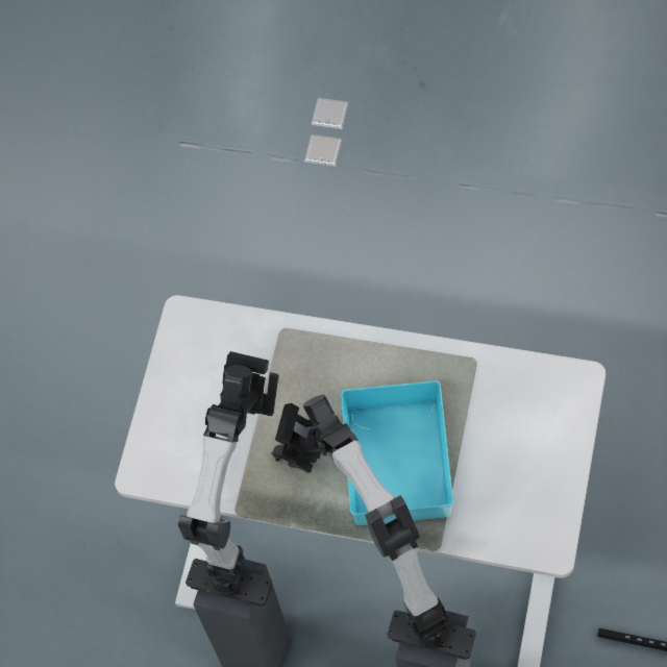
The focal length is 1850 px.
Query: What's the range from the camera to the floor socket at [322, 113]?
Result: 569 cm
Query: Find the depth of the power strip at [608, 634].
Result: 488 cm
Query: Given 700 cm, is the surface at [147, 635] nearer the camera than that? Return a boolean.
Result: true
